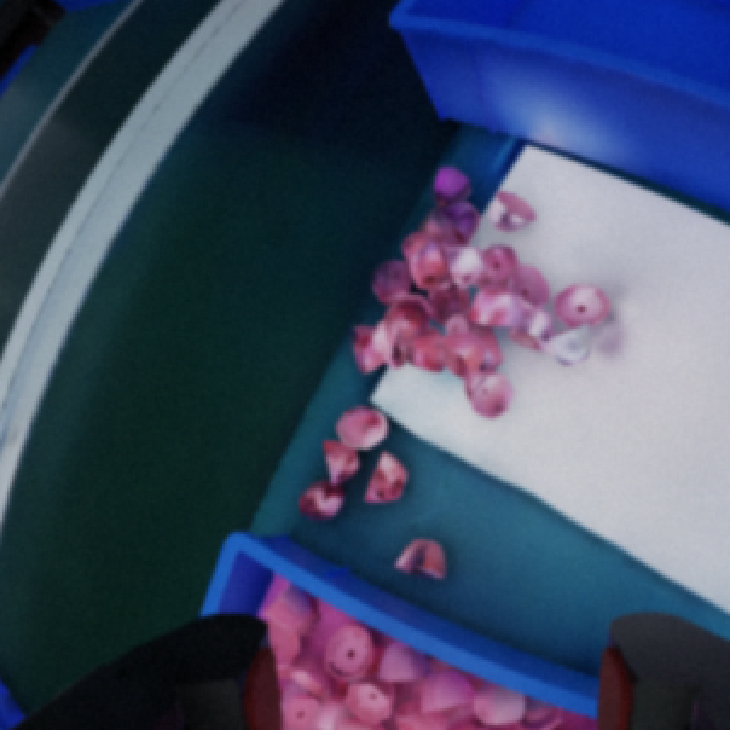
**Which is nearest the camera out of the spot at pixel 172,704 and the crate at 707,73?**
The closer one is the spot at pixel 172,704.

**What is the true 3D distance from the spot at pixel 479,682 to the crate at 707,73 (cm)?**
That's roughly 53.9 cm.

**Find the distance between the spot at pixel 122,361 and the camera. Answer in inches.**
Roughly 21.2 in from the viewpoint.

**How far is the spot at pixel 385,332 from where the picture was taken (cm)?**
It's 35.0 cm away.

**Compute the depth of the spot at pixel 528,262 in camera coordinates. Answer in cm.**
Close to 36.4 cm.

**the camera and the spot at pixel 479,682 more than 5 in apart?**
yes

